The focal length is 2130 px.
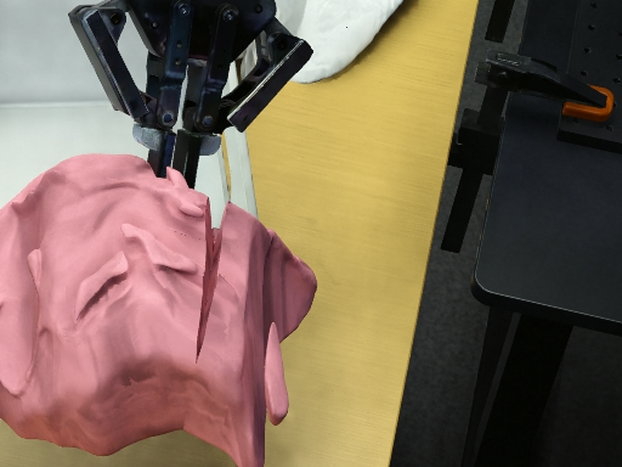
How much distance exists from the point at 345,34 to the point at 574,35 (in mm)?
184

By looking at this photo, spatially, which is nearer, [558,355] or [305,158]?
[305,158]

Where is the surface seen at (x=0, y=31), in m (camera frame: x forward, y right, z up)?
(1.519, -0.222, 0.144)

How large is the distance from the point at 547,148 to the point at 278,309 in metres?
0.46

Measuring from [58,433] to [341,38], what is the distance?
1.844 feet

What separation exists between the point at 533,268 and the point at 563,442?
2.747 feet

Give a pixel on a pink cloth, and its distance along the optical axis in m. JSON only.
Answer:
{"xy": [157, 325], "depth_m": 1.118}

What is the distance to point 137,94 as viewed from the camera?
1.11 meters

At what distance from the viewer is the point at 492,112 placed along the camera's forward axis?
5.414ft

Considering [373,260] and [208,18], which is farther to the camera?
[373,260]

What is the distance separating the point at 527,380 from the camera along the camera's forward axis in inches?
81.50

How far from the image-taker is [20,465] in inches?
55.05

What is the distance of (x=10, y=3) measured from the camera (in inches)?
58.99

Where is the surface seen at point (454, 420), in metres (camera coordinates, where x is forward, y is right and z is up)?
(2.347, 0.159, -0.206)

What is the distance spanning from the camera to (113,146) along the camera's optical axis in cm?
156.2

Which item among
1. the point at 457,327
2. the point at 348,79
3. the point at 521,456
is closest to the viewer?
the point at 348,79

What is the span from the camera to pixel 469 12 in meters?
1.70

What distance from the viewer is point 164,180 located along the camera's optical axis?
1.12 metres
